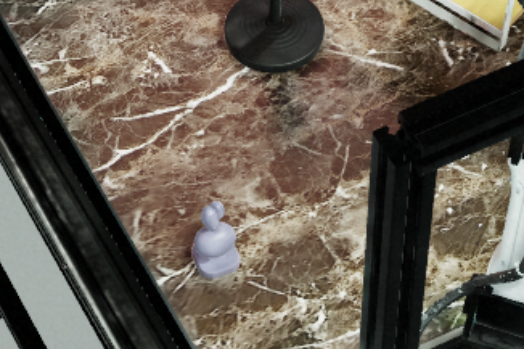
<question>So how far is the black microphone stand near <270, 24> from the small purple toy near <214, 258>, in feet? No need to be exact. Answer in a sentence.</question>
<answer>The Euclidean distance from the black microphone stand near <270, 24> to the small purple toy near <214, 258> measures 1 foot.</answer>
<question>teleop here, will the small purple toy near <214, 258> fit between the pads at 0.07 feet open? (yes/no)</question>
<answer>No.</answer>
